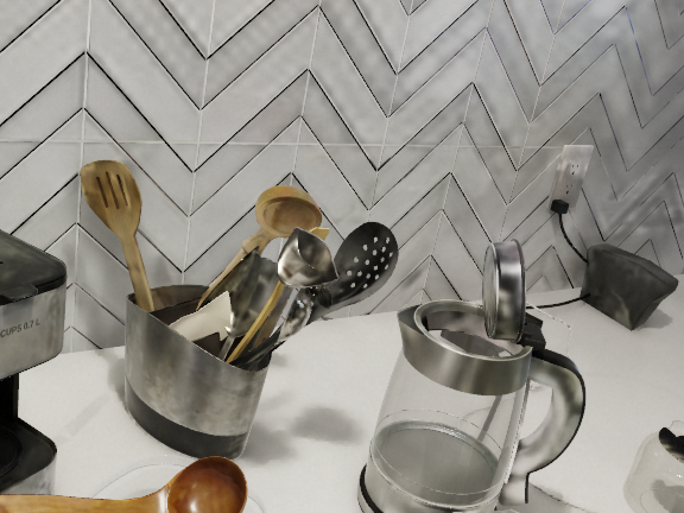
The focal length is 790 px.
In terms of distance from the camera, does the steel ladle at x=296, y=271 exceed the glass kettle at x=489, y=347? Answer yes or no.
No.

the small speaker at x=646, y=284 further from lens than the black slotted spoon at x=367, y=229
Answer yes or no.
Yes.

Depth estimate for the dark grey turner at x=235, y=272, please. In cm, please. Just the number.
90.1

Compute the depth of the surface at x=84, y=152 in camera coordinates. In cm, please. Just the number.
96.2

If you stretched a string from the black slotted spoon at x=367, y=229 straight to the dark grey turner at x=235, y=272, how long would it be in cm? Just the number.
16.3

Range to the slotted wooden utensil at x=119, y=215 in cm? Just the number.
92.3

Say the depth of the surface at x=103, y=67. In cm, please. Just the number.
93.1

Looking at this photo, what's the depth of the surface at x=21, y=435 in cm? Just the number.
83.7

